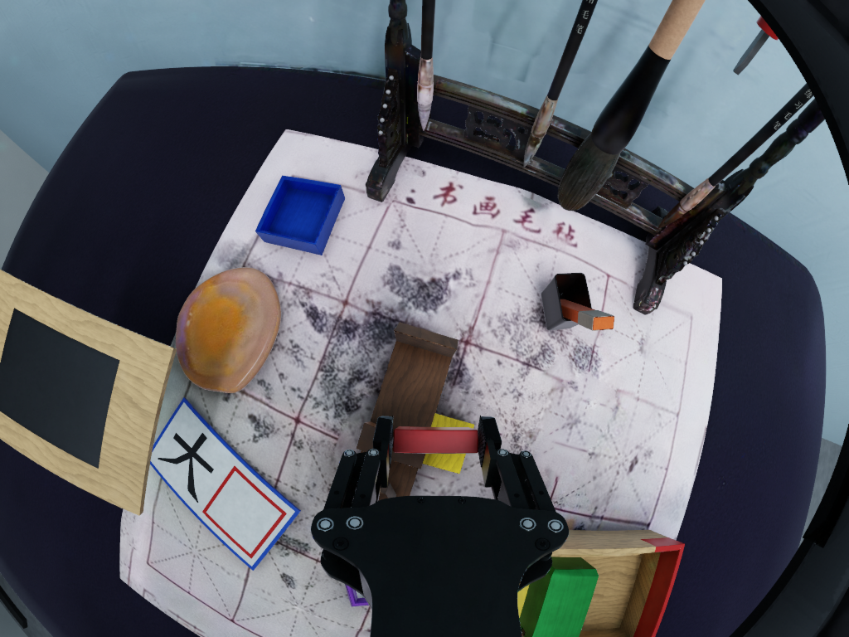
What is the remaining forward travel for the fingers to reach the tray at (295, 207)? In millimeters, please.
Approx. 172 mm.
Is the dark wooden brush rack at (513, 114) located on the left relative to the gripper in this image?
No.
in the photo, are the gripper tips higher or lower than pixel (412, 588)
Higher.
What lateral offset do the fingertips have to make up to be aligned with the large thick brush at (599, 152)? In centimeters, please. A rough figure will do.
10 cm right.
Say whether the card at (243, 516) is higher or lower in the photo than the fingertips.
Lower.
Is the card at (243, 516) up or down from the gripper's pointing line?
Down.
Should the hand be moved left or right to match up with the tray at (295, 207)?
Left.
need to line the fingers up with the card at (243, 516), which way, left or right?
Left.
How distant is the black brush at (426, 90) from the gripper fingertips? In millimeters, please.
Approx. 216 mm.
